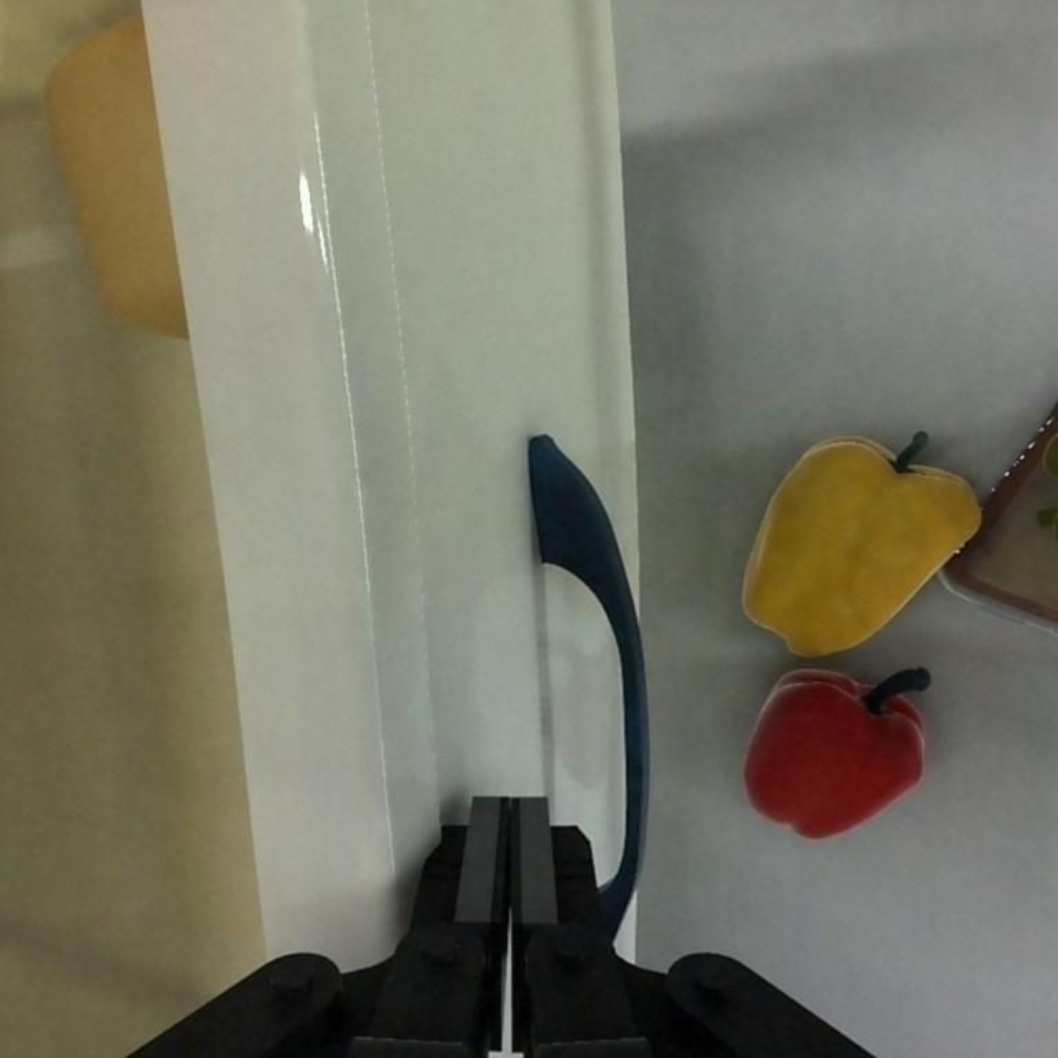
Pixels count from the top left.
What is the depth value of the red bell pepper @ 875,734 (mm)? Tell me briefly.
I'd say 343 millimetres.
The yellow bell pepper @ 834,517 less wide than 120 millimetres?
Yes.
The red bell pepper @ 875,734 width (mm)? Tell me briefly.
About 68 millimetres across.
